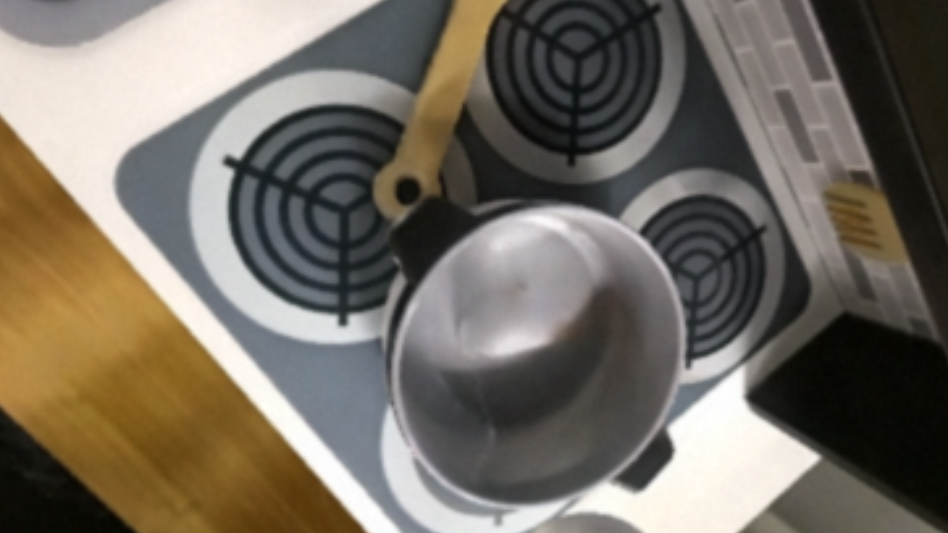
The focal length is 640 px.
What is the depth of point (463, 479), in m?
0.254
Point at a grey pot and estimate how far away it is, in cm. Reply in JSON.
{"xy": [558, 358], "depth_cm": 31.6}
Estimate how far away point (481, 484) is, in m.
0.259
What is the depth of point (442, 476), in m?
0.242
